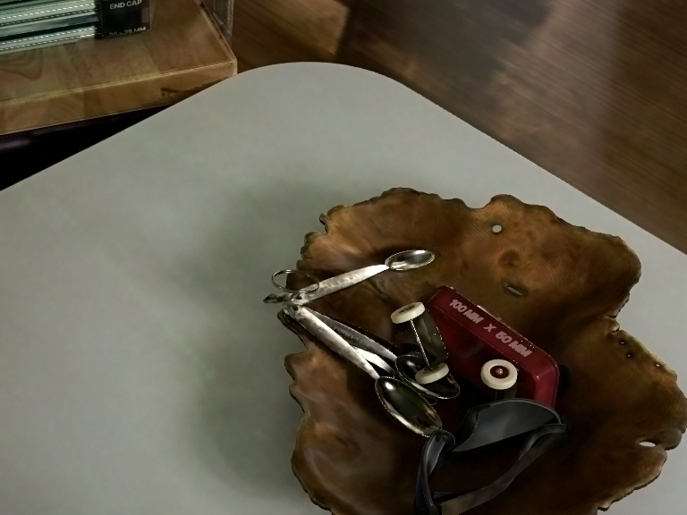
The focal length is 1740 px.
From the viewpoint of this photo, the measuring spoons seen at (x=402, y=393) is 1.1 m away.
Of the spot at (x=260, y=444) and the spot at (x=190, y=14), the one sitting further away is the spot at (x=190, y=14).
A straight line from the spot at (x=258, y=366) to the measuring spoons seen at (x=402, y=393) would be 0.1 m long.
Comparing the spot at (x=656, y=191) and the spot at (x=146, y=287), the more distant object is the spot at (x=656, y=191).
